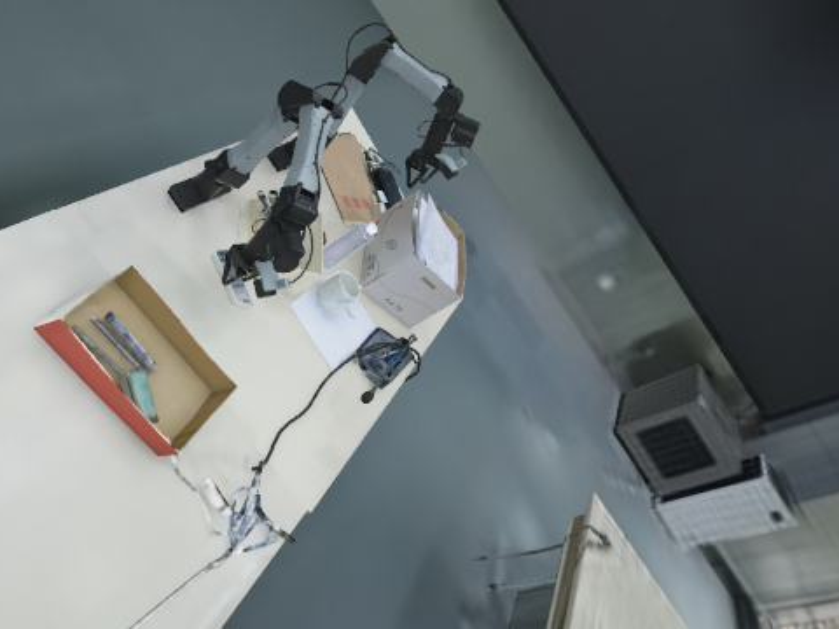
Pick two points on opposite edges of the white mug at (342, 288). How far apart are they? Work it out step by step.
Real size ≈ 12.5 cm
Edges: (320, 304), (356, 279)
Size in the image = √((356 − 320)² + (304 − 279)²) = 44 px
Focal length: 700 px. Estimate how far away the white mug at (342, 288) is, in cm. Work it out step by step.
Depth = focal length × real size ÷ size in the image = 700 × 12.5 ÷ 44 = 198.9 cm
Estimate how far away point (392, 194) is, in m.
2.437
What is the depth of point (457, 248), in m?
2.272
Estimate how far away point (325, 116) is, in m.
1.456
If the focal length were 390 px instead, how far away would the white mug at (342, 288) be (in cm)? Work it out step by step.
Depth = focal length × real size ÷ size in the image = 390 × 12.5 ÷ 44 = 110.8 cm
